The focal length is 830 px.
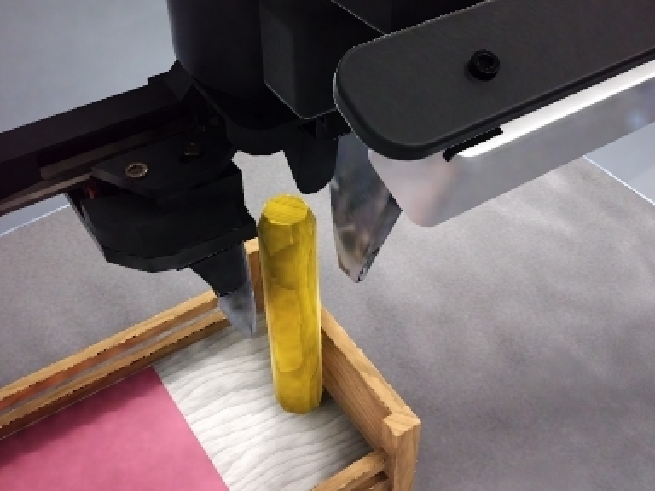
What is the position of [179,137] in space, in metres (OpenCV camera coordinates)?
(-0.034, -0.025, 0.194)

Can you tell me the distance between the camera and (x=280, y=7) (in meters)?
0.163

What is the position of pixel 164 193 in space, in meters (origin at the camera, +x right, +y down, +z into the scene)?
(-0.036, -0.011, 0.184)

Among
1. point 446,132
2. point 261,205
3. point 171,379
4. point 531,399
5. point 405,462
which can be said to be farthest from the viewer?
point 261,205

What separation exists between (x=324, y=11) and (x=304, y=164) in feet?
0.199

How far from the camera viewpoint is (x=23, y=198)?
0.616 ft

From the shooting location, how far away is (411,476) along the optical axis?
0.959 ft

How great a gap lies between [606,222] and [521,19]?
33.6cm

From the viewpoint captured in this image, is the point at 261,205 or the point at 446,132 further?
the point at 261,205

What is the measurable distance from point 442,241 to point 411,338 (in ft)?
0.223

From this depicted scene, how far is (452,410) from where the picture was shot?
36.7cm

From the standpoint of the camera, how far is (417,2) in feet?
0.446

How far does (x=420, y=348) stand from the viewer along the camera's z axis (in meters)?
0.391

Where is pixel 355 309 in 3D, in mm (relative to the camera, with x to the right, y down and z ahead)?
(14, 31, 409)

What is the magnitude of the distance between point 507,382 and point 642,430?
0.061m

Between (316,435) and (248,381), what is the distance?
0.036m

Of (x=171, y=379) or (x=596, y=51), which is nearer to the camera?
(x=596, y=51)

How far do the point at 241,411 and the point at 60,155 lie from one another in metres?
0.153

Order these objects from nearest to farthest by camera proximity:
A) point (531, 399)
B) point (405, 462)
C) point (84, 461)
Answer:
point (405, 462), point (84, 461), point (531, 399)

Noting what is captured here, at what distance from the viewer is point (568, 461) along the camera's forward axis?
0.348 metres

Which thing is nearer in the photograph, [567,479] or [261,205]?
[567,479]

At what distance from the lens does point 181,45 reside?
0.623 ft

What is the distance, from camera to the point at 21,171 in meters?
0.182
